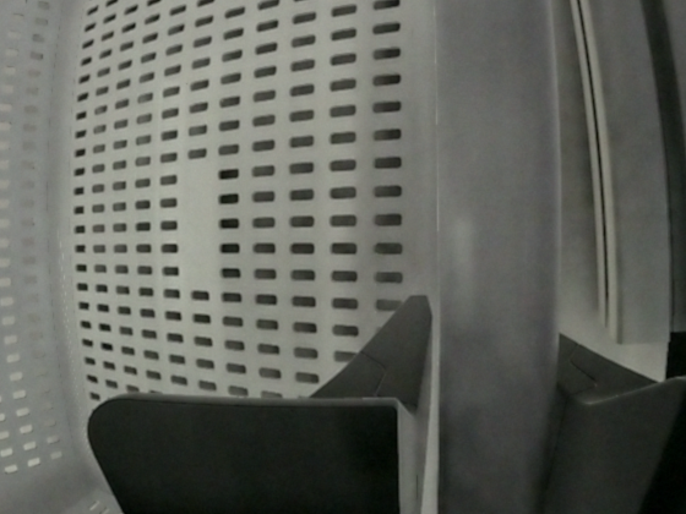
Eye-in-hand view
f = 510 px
Prompt: Is the closest approach of the TCP's axis to the aluminium clothes rack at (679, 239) within 3 centimetres?
Response: No.

Prompt: how far away is the aluminium clothes rack from the camera in this shot
No need to be exact. Write numbers in words.
Response: Fourteen centimetres.

